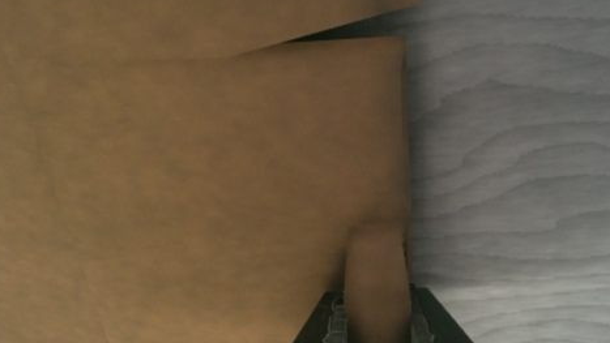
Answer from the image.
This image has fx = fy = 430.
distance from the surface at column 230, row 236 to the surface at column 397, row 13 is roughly five centimetres
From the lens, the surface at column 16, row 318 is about twelve centimetres away.
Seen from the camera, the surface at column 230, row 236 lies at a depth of nine centimetres.
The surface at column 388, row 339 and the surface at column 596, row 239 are five centimetres apart.
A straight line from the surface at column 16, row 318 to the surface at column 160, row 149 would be seven centimetres long.
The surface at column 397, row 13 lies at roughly eight centimetres from the camera.
